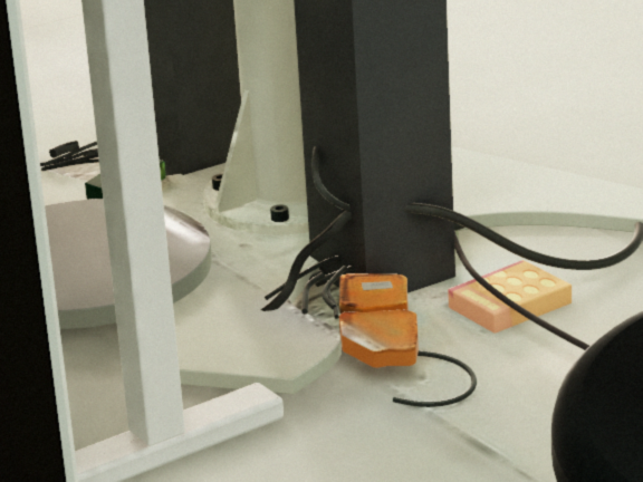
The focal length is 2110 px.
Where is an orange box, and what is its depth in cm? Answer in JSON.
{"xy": [386, 316], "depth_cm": 263.1}
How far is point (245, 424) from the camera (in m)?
2.48
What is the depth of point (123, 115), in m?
2.25
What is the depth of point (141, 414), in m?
2.40
